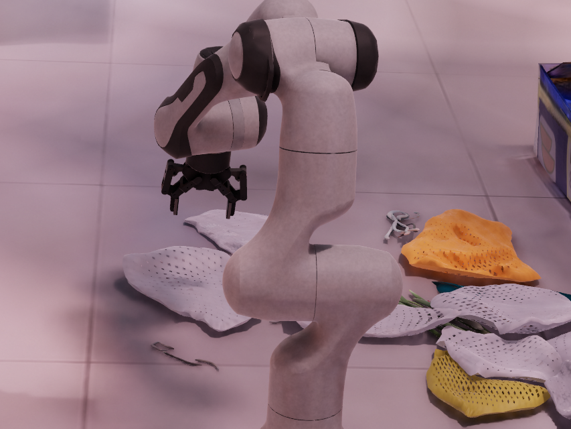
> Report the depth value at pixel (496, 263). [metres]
3.70m
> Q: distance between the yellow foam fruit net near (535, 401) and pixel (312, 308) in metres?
0.59m
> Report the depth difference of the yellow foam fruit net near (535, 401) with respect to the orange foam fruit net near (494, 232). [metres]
-0.62m
